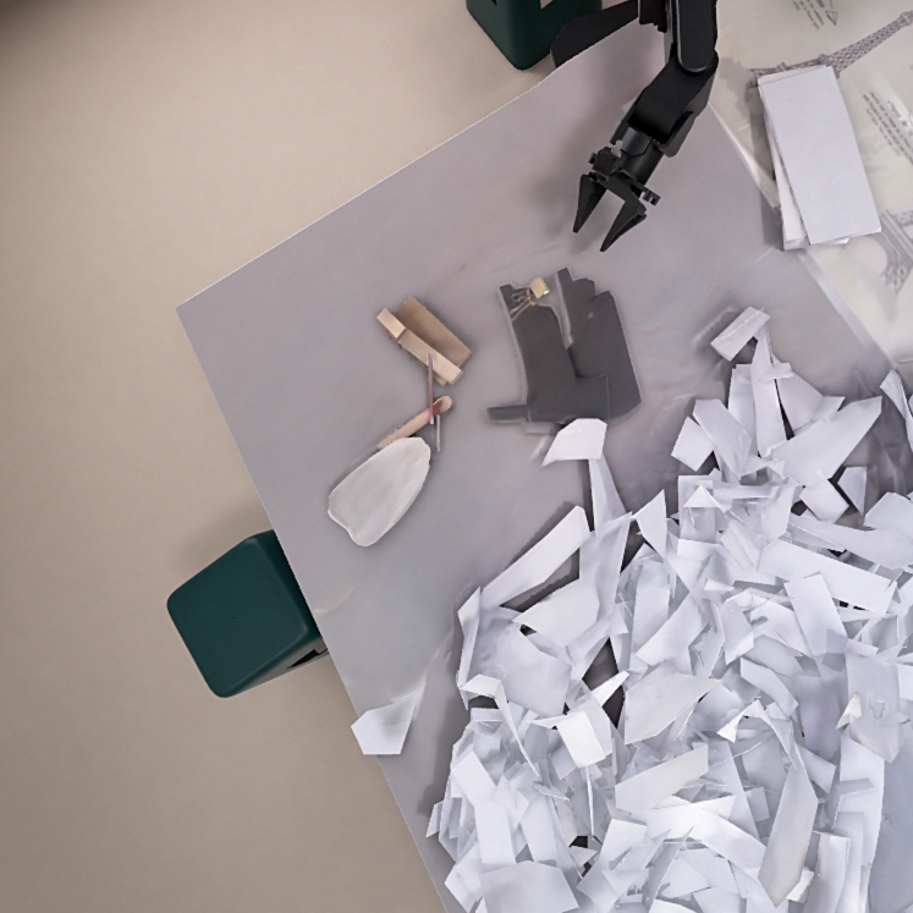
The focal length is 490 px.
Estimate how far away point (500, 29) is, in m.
1.574
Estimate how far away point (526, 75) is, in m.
1.641
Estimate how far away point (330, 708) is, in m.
1.520
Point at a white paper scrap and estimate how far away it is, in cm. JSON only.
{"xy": [830, 440], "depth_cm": 71.6}
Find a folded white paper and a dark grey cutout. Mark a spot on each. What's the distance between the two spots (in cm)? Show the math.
Folded white paper: pixel (813, 165), depth ≈ 73.8 cm
Dark grey cutout: pixel (594, 341), depth ≈ 80.0 cm
Difference across the image ≈ 40.7 cm
Depth difference = 80.0 - 73.8 = 6.2 cm
Straight-line distance = √(difference across the image² + depth difference²) = √(40.7² + 6.2²) = 41.2 cm
